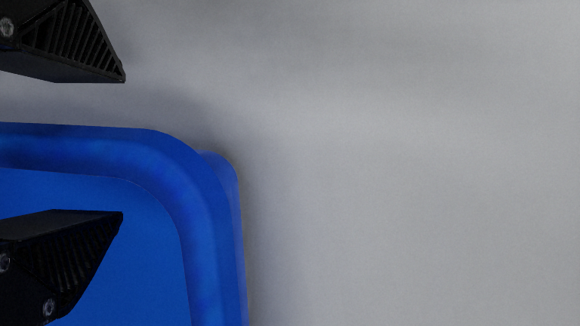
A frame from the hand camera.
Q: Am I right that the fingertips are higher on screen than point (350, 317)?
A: Yes
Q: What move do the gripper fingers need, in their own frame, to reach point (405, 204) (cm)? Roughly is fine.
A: Right 11 cm, down 2 cm, forward 4 cm
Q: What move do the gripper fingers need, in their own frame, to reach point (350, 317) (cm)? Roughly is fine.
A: Right 9 cm, down 7 cm, forward 6 cm
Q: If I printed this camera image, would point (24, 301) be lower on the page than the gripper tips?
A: Yes
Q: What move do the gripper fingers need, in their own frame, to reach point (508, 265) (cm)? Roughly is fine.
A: Right 15 cm, down 5 cm, forward 4 cm
